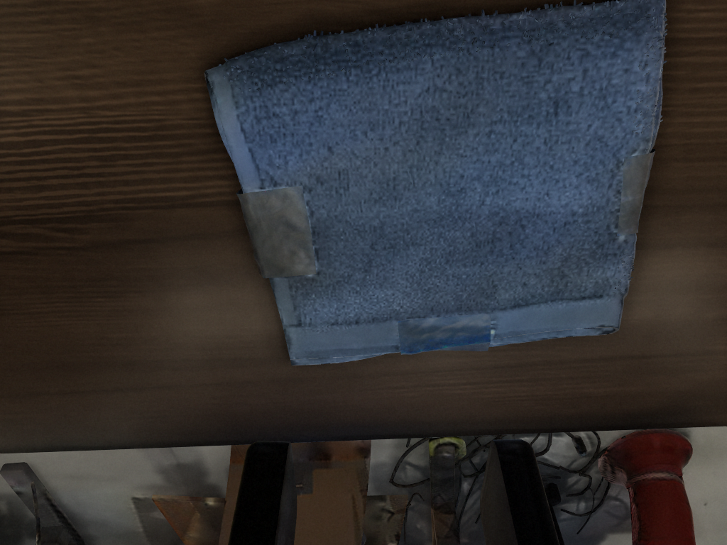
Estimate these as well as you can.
the spot at pixel column 345, row 240 vs the spot at pixel column 433, row 66 closest: the spot at pixel column 433, row 66
depth of the blue towel at pixel column 406, row 244: 11.2in
depth reading for the spot at pixel column 14, row 125: 9.8in
range delta the spot at pixel column 580, row 329 minus the spot at pixel column 270, row 239: 1.7in
the spot at pixel column 433, row 198 distance to camera: 10.6in
